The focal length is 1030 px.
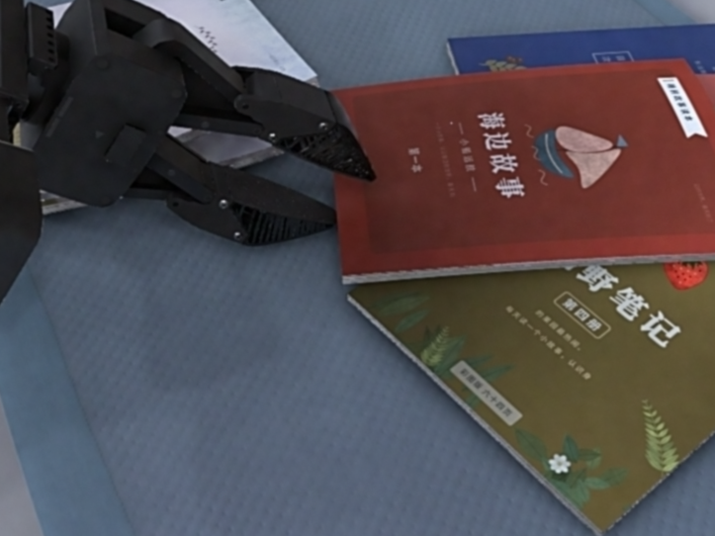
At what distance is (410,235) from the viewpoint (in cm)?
52.5

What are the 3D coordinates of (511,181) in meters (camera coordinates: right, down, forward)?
(0.082, -0.046, 0.548)

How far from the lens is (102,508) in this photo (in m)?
0.438

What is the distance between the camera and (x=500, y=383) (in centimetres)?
47.7

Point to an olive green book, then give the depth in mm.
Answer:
(549, 356), 486 mm

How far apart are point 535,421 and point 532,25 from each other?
1.083 ft

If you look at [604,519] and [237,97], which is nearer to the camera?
[604,519]

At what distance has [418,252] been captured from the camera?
518 millimetres

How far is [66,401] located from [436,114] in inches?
10.34

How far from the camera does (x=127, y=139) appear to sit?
448 mm

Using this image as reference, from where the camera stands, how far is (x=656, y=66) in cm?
62.3

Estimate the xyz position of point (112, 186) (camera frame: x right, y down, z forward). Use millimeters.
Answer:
(-112, -37, 467)

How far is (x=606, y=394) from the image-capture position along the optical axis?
47.3 centimetres

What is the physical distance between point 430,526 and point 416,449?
38mm

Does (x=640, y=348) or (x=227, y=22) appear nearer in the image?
(x=640, y=348)

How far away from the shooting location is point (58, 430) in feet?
1.522

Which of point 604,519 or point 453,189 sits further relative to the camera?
point 453,189

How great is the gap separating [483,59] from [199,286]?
0.815 feet

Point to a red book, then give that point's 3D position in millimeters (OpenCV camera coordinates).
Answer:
(578, 143), at (121, -68, 567)
